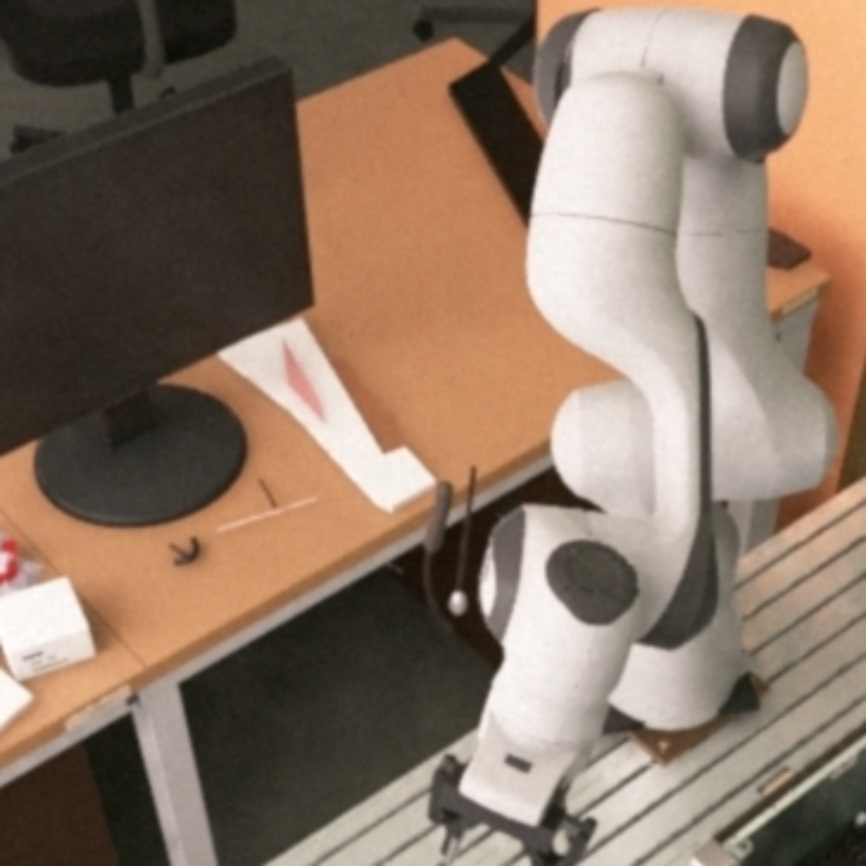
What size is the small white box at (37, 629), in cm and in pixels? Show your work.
Real size ≈ 9.0 cm
Endpoints: (2, 641), (82, 615)
Size in the image = √((82 − 2)² + (641 − 615)²) = 84 px
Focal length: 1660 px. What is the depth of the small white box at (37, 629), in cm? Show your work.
Depth = focal length × real size / size in the image = 1660 × 9.0 / 84 = 177.9 cm
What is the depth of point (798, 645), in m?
1.80
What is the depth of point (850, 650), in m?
1.79
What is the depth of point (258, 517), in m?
2.02
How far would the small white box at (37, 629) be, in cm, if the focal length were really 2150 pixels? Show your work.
Depth = focal length × real size / size in the image = 2150 × 9.0 / 84 = 230.4 cm
